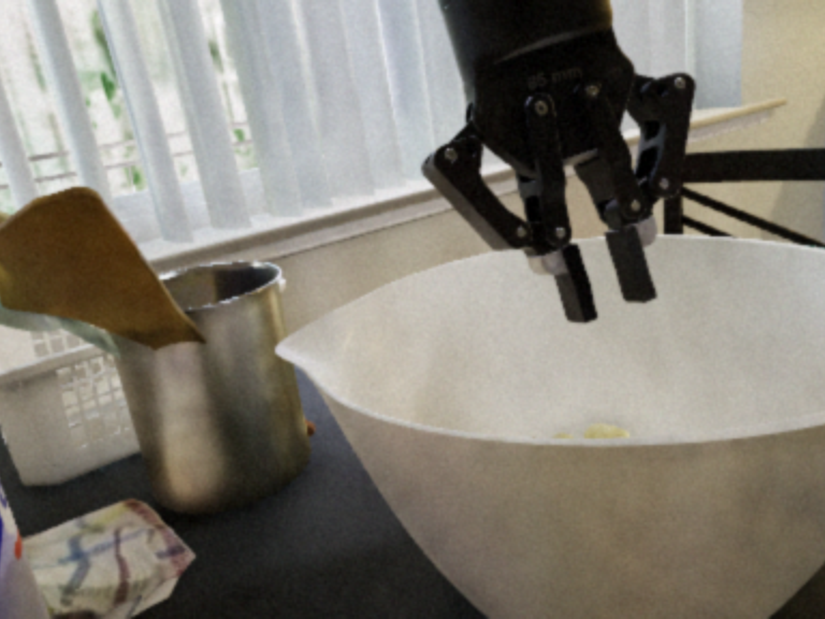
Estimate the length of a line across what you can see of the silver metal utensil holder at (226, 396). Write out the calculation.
True size ≈ 20.6 cm
Edges: (187, 268), (228, 511)
Size in pixels = √((228 - 187)² + (511 - 268)²) = 246 px
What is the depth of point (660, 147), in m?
0.33
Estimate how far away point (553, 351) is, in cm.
47.9
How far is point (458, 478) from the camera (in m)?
0.25
